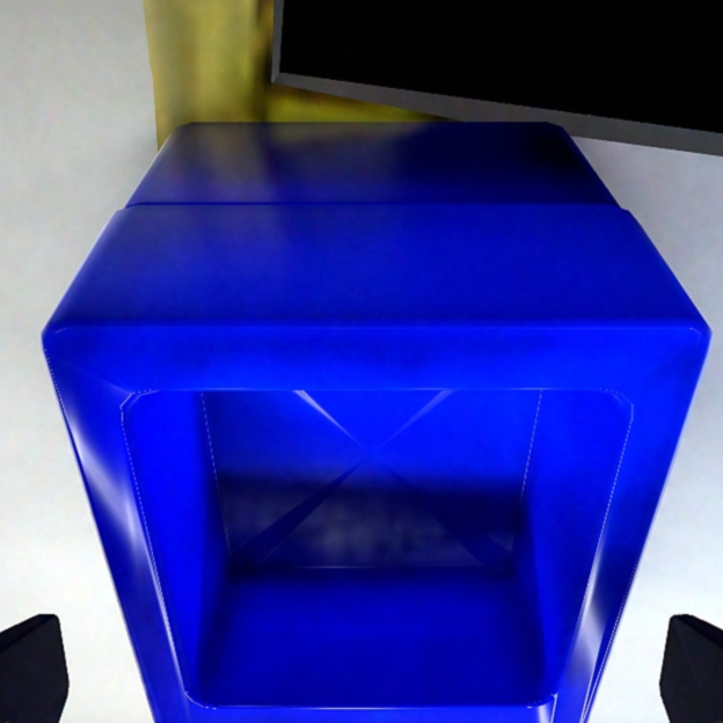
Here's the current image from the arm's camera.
Operator: Where along the depth axis is the blue tray near <499, 509>, counting from the camera?
Options: 7 centimeters | 13 centimeters
Robot: 13 centimeters
Operator: camera to the spot at <541, 229> distance pls
Options: 5 centimeters | 18 centimeters | 36 centimeters | 9 centimeters
Robot: 9 centimeters
Operator: How far away from the viewer does the spot at <410, 292> sit?
Options: 4 centimeters | 6 centimeters | 8 centimeters
Robot: 8 centimeters
Operator: Tell me the distance from the viewpoint to the spot at <360, 28>.
Options: 38 centimeters | 77 centimeters
Robot: 77 centimeters
Operator: how far between the spot at <410, 292> and the spot at <488, 49>
Options: 17 centimeters | 80 centimeters | 48 centimeters | 29 centimeters
Robot: 80 centimeters
Operator: Which is further off, the spot at <488, 49> or the spot at <7, 284>?
Options: the spot at <488, 49> | the spot at <7, 284>
Robot: the spot at <488, 49>
Operator: Depth estimate for the spot at <254, 67>, please.
Options: 44 centimeters | 7 centimeters | 23 centimeters | 13 centimeters
Robot: 13 centimeters
Operator: I want to know how far the spot at <666, 239> is from the camera.
Options: 23 centimeters | 9 centimeters | 15 centimeters | 6 centimeters
Robot: 15 centimeters
